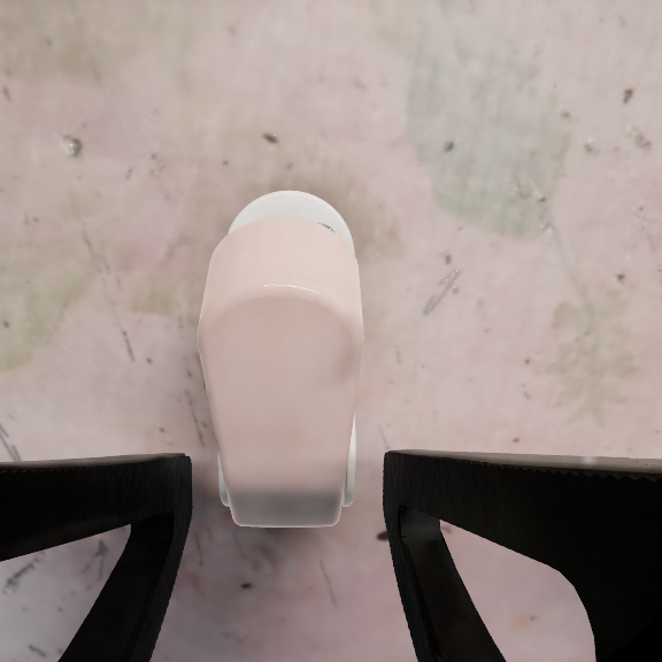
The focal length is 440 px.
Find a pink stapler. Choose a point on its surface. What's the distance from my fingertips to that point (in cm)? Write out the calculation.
Where the fingertips would meet: at (290, 486), depth ≈ 8.8 cm
Pink stapler: at (268, 372), depth ≈ 5.4 cm
Ahead = object depth − fingertip depth = 5.4 − 8.8 = -3.4 cm
Right of the fingertips ≈ -0.2 cm
Down from the fingertips ≈ -2.6 cm
Total distance = √(ahead² + right² + down²) = √((-3.4)² + (-0.2)² + (-2.6)²) = 4.3 cm
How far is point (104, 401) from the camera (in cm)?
10.8
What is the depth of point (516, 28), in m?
0.086
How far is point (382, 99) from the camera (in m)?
0.090
